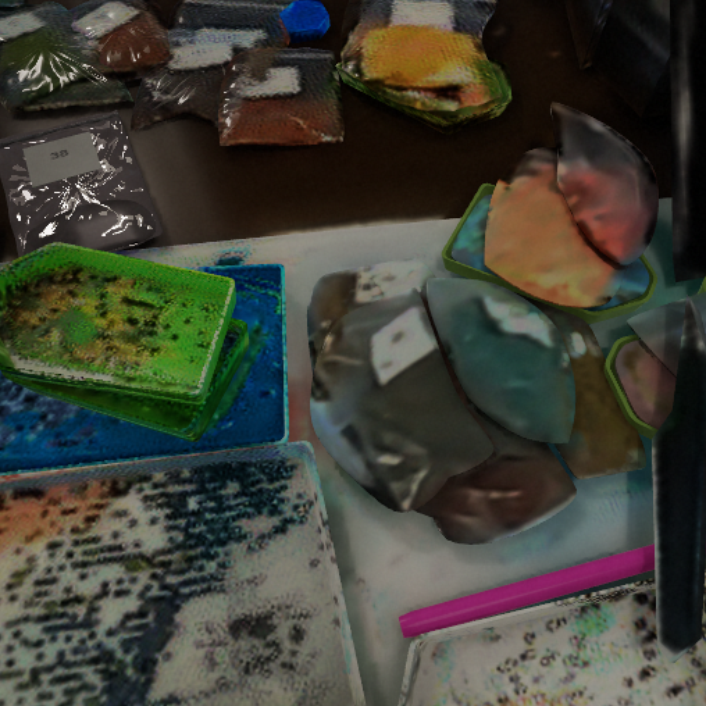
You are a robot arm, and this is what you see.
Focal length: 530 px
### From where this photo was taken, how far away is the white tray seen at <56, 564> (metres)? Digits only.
0.160

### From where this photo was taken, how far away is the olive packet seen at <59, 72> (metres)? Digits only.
0.292

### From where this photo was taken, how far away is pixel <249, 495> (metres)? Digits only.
0.168

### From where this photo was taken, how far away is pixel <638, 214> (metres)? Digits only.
0.205

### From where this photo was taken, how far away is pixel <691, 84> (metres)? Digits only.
0.208

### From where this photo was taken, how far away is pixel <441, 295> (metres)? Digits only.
0.199

